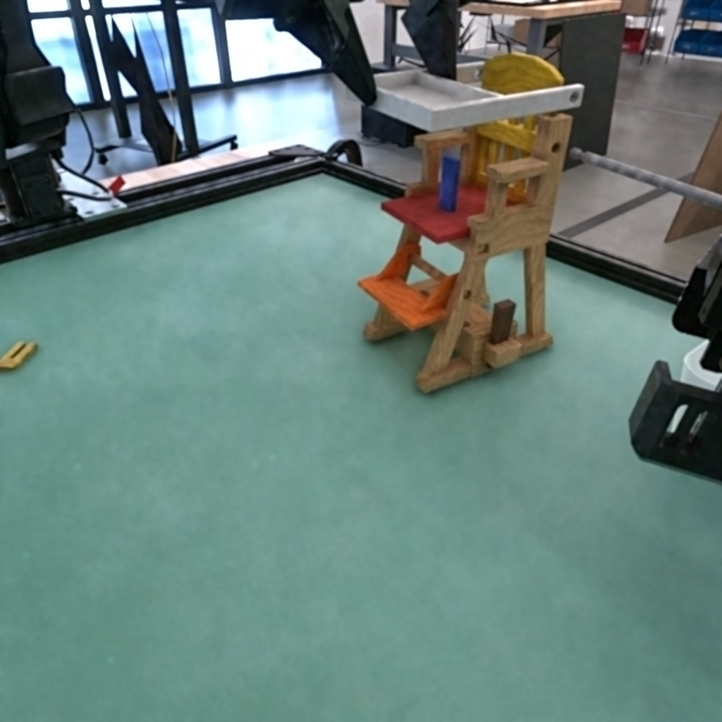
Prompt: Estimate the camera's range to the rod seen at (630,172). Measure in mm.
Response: 325 millimetres

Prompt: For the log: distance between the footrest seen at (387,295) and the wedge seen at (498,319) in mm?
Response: 81 millimetres

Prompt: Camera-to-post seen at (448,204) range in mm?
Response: 396 millimetres

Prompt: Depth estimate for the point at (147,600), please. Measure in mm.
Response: 292 millimetres

